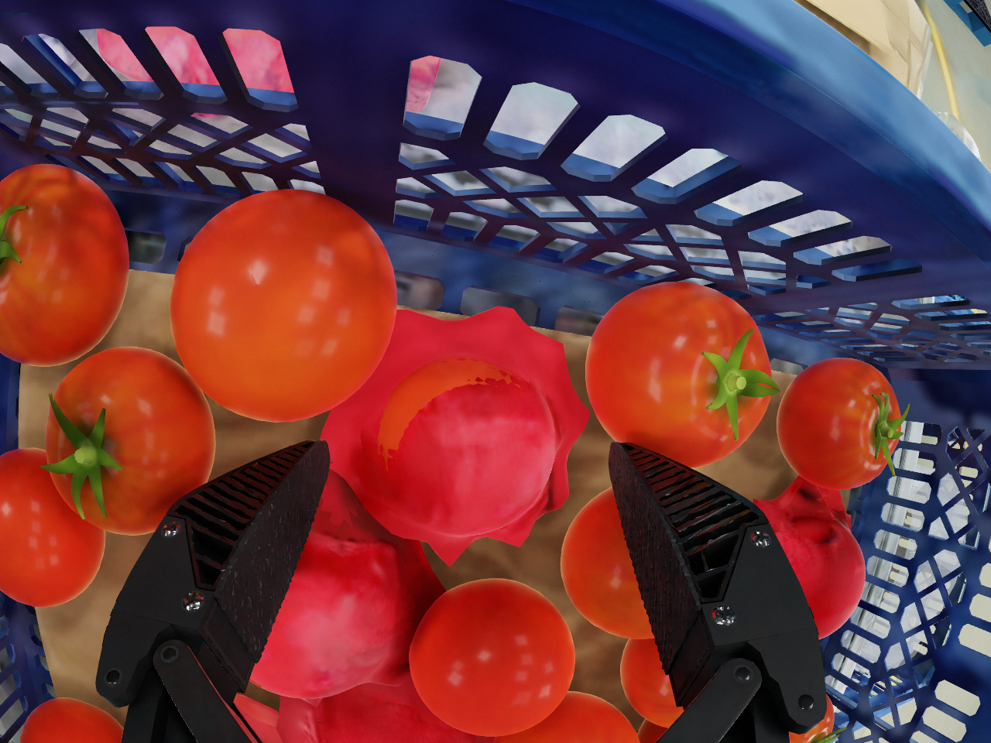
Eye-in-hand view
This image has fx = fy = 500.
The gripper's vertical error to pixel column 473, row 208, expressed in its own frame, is 7 centimeters up.
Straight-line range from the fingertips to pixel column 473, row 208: 7 centimeters.
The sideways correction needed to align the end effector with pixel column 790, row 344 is 16 centimeters right.
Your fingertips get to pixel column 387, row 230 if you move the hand 3 centimeters left, 5 centimeters up and 5 centimeters forward.
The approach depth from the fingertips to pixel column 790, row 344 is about 7 centimeters.
